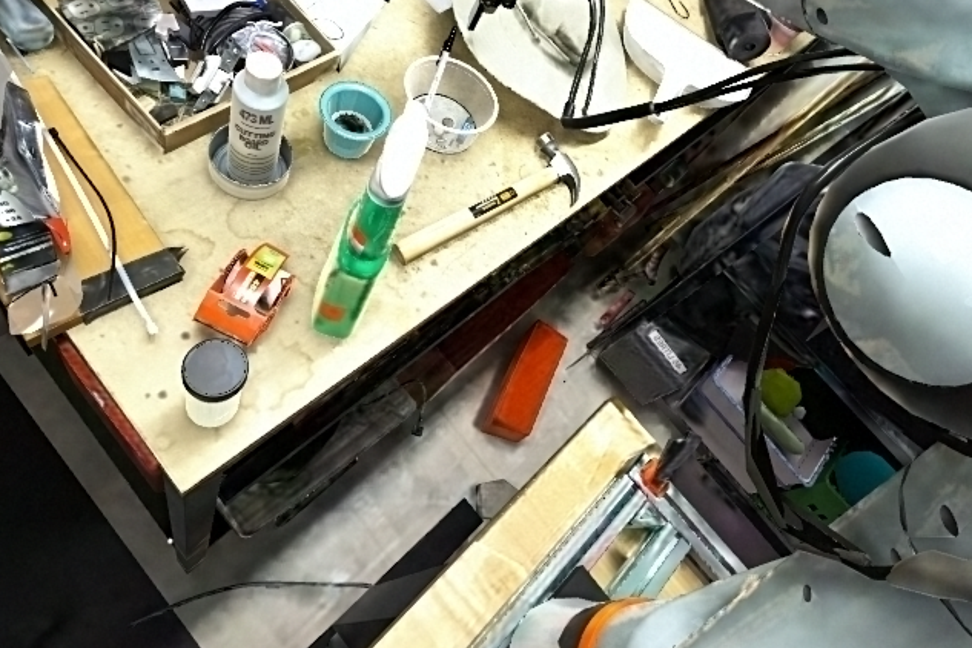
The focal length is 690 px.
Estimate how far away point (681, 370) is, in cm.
166.4
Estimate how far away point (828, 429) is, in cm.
165.0
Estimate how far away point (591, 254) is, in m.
1.801
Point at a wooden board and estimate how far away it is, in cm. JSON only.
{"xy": [132, 246], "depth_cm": 66.4}
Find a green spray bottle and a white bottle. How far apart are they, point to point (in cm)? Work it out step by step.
Green spray bottle: at (357, 238), depth ≈ 59.0 cm
White bottle: at (258, 157), depth ≈ 71.0 cm
Difference across the image ≈ 15.2 cm
Depth difference = 71.0 − 59.0 = 12.0 cm
Distance = √(difference across the image² + depth difference²) = √(15.2² + 12.0²) = 19.4 cm
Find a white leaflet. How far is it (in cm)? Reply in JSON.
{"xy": [355, 2], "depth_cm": 92.1}
